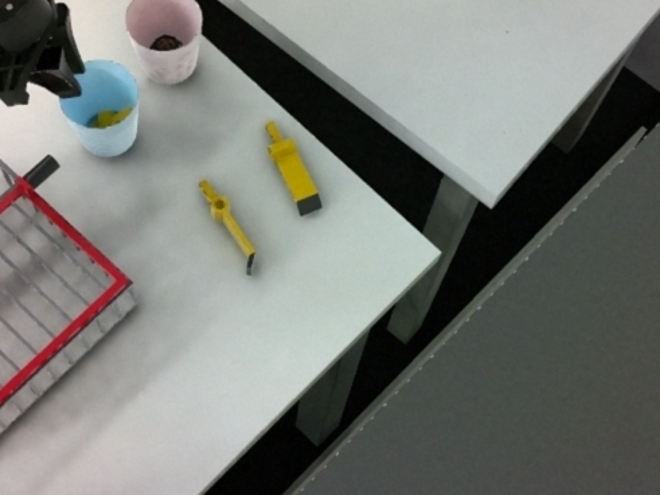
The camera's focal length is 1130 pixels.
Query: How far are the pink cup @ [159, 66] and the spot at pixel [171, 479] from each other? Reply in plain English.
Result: It comes to 0.406 metres.
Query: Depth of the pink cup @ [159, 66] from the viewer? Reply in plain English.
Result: Roughly 1.134 metres from the viewpoint.
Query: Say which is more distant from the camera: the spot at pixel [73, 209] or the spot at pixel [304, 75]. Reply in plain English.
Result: The spot at pixel [304, 75] is farther.
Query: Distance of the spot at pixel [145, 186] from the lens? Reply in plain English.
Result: 1.140 metres, roughly.
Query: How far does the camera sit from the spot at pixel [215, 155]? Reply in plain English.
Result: 1.158 metres or so.
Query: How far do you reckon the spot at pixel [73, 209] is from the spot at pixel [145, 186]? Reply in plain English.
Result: They're about 0.075 metres apart.
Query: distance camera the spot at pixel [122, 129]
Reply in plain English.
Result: 1.090 metres.
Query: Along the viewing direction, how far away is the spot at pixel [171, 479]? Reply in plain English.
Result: The spot at pixel [171, 479] sits about 1.037 metres away.
